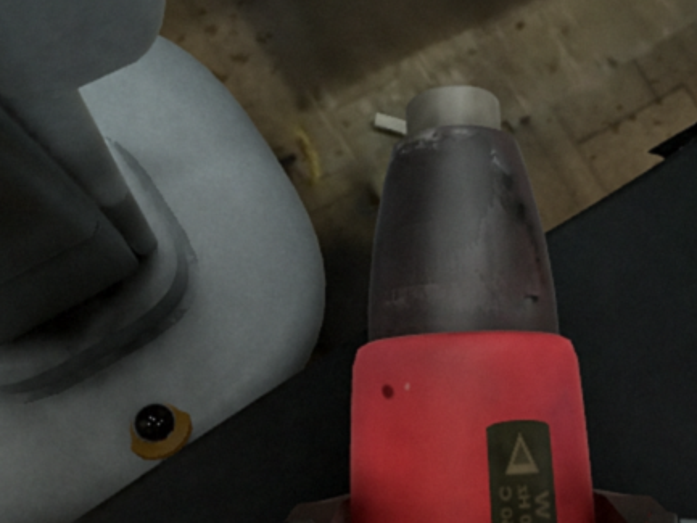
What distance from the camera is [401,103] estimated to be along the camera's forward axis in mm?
1154

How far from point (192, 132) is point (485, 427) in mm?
709

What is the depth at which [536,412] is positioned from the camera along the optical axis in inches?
6.99

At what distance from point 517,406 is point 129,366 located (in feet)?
2.117

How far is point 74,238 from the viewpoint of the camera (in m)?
0.431

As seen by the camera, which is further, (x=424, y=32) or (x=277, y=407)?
(x=424, y=32)

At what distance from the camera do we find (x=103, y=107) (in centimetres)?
81.3

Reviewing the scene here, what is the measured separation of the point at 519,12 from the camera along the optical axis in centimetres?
122.1

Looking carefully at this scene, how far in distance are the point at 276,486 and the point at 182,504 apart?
0.033m

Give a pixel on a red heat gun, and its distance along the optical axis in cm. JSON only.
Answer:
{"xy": [437, 407], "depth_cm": 17.8}

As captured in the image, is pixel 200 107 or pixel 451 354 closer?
pixel 451 354

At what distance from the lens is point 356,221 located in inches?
43.35

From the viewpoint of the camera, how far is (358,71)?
1.156 meters

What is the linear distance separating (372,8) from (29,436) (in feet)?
2.771

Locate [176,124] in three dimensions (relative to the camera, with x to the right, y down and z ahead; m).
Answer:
(-0.195, -0.157, 0.822)

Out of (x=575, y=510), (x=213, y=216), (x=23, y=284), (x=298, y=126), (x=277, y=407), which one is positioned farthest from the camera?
(x=298, y=126)

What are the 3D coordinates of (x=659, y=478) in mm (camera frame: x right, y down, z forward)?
(131, 92, 272)

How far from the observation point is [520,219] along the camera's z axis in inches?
7.88
